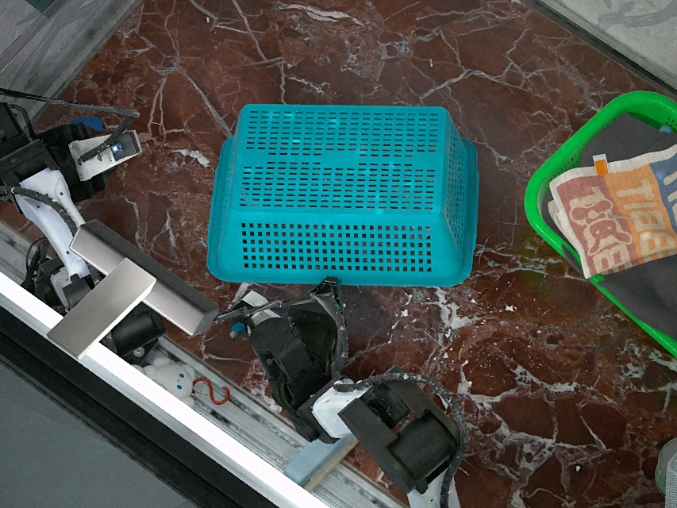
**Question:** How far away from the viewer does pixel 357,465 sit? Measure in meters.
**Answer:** 3.71

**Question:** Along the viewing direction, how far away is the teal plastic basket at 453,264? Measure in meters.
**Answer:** 3.68

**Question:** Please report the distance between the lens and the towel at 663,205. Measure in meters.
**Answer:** 3.74

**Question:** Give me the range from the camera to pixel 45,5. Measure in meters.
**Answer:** 3.60

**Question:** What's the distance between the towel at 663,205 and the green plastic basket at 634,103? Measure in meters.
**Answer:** 0.16

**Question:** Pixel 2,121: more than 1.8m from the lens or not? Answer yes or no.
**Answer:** Yes.

